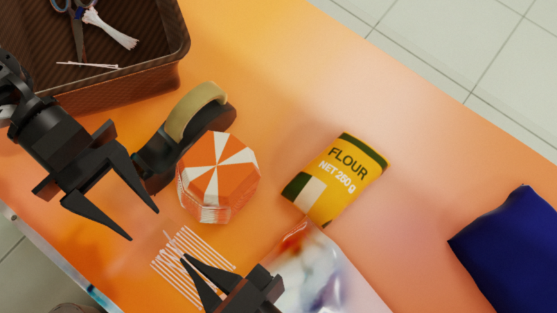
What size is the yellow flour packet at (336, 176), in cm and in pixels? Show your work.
Physical size ≈ 14.7 cm
Opposite edges: (301, 210), (370, 145)
Size in the image = √((370 - 301)² + (210 - 145)²) = 95 px
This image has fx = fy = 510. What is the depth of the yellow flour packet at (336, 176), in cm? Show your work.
Distance = focal length · physical size / size in the image = 510 · 14.7 / 95 = 78.9 cm
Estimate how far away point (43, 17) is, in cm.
88.9
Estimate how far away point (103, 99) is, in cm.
78.0
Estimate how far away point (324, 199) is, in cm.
74.6
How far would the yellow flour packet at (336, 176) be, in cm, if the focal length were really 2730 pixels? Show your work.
Distance = focal length · physical size / size in the image = 2730 · 14.7 / 95 = 422.4 cm
